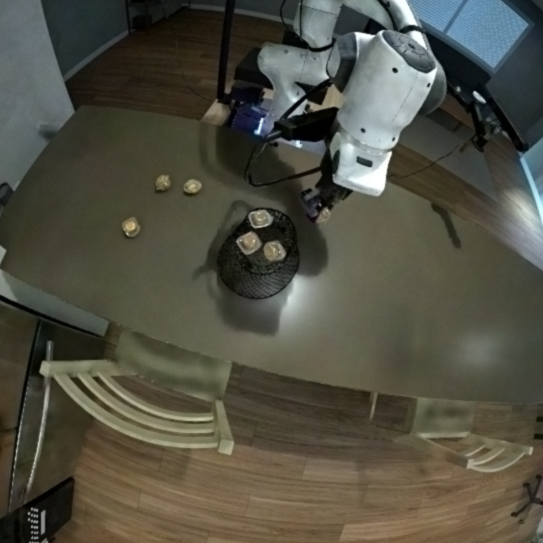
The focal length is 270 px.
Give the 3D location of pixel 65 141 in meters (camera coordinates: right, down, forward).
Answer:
(-0.686, -0.431, 0.661)

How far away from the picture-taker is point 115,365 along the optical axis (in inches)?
28.97

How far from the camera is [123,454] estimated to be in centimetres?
110.6

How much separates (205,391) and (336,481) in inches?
44.57

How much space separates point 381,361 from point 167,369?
621 millimetres

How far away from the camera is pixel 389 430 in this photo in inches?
37.82

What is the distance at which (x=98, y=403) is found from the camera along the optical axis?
1177 mm

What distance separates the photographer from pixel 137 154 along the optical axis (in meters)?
0.68

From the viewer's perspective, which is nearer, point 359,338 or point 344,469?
point 359,338

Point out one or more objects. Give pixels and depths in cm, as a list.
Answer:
- black wire basket (253, 265): 51.4 cm
- wooden chair (126, 358): 76.2 cm

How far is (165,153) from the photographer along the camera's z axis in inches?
27.51

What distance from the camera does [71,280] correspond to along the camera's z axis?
0.54 m

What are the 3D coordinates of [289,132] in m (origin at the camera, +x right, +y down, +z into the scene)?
(0.024, -0.192, 0.346)

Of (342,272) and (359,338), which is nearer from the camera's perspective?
(359,338)

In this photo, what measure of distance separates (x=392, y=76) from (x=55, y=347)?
1.19 metres

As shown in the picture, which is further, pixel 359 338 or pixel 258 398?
pixel 258 398

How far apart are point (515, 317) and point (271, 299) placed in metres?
0.95

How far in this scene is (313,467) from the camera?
1.26 metres
